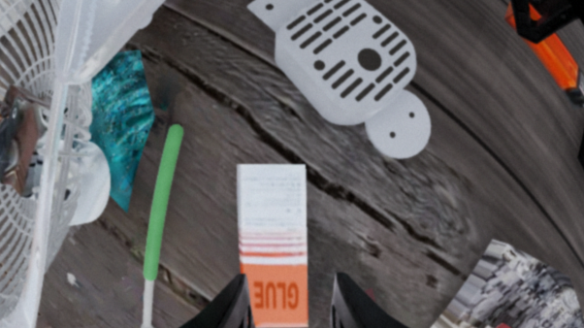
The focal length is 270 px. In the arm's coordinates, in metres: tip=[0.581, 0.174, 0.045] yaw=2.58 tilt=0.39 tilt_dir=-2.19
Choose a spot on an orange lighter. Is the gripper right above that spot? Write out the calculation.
Orange lighter: at (565, 76)
Going straight down, the gripper lands at: (287, 253)
Error right in the picture ≈ 0.159 m
Error up in the picture ≈ 0.099 m
Picture right, in the arm's axes = (cos(yaw), sin(yaw)) = (cos(2.58), sin(2.58)) = (-0.846, 0.533)
Picture up, in the arm's axes = (-sin(yaw), cos(yaw)) = (-0.533, -0.846)
Move = error right × picture right + error up × picture up = 0.159 × (-0.846, 0.533) + 0.099 × (-0.533, -0.846) = (-0.187, 0.001) m
Target = tip + move = (0.581, 0.174) + (-0.187, 0.001) = (0.394, 0.175) m
Length of the move = √((-0.187)² + 0.001²) = 0.187 m
Lined up (within 0.02 m)? 0.187 ≥ 0.02, so no
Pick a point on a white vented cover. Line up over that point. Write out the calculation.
White vented cover: at (330, 46)
Going straight down, the gripper lands at: (287, 253)
Error right in the picture ≈ 0.024 m
Error up in the picture ≈ 0.111 m
Picture right, in the arm's axes = (cos(yaw), sin(yaw)) = (cos(2.58), sin(2.58)) = (-0.846, 0.533)
Picture up, in the arm's axes = (-sin(yaw), cos(yaw)) = (-0.533, -0.846)
Move = error right × picture right + error up × picture up = 0.024 × (-0.846, 0.533) + 0.111 × (-0.533, -0.846) = (-0.079, -0.081) m
Target = tip + move = (0.581, 0.174) + (-0.079, -0.081) = (0.502, 0.093) m
Length of the move = √((-0.079)² + (-0.081)²) = 0.113 m
Lined up already (within 0.02 m)? 0.113 ≥ 0.02, so no
